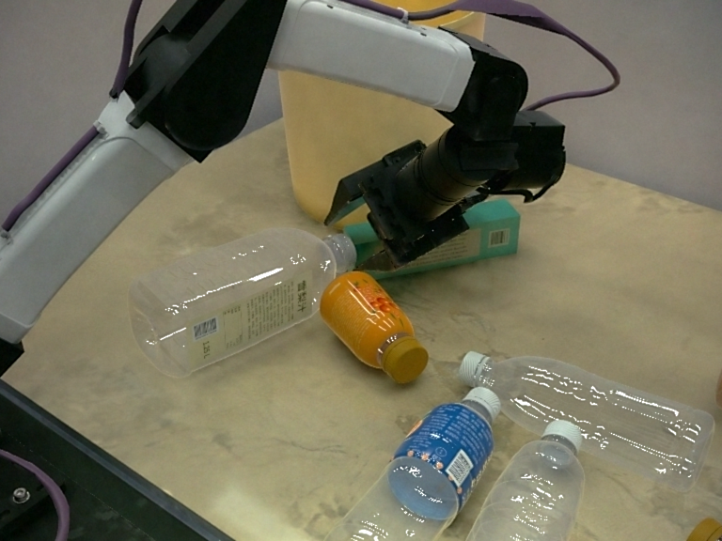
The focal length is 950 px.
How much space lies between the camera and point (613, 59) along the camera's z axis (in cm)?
111.8

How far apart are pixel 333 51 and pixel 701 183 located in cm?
59.3

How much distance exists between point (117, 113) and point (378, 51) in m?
0.199

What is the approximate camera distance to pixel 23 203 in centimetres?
67.9

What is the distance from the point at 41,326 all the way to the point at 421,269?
393 mm

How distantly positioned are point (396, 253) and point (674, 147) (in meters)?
0.419

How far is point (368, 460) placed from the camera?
2.571 ft

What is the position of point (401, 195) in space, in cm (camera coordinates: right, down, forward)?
(3.8, -7.0, 88.3)

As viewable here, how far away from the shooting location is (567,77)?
3.830 ft

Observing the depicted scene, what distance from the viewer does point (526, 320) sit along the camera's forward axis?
3.090 ft

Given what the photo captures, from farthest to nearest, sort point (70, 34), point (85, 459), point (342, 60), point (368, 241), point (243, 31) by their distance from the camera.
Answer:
point (70, 34) → point (368, 241) → point (85, 459) → point (342, 60) → point (243, 31)

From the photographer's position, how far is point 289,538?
71.6 centimetres

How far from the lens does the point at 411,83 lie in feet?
2.446

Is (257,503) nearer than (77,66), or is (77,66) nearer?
(257,503)

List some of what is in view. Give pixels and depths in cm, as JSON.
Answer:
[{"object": "orange plastic bottle", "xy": [353, 294], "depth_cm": 87.3}, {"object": "large clear plastic bottle", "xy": [183, 309], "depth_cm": 83.0}]

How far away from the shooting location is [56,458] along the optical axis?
80.4cm

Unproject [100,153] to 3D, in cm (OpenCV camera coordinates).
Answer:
(-18.5, -8.3, 67.0)

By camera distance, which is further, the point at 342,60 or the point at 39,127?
the point at 39,127
